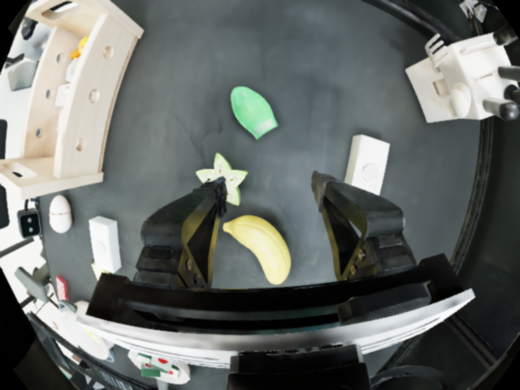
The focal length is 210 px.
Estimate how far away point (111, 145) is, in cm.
20.8
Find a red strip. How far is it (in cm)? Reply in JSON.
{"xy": [59, 279], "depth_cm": 24.5}
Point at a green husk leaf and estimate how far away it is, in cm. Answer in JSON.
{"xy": [251, 109], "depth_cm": 19.8}
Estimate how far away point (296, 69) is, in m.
0.191
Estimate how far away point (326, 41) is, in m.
0.183
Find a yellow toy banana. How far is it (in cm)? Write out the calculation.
Location: (272, 256)
Endpoints: (253, 252), (277, 230)
Apparent size = √((277 - 253)² + (252 - 230)²) = 33 px
Real size ≈ 3.2 cm
Distance = focal length · real size / apparent size = 210 · 3.2 / 33 = 20.4 cm
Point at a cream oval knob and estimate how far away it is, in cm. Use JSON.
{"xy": [460, 96], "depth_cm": 10.4}
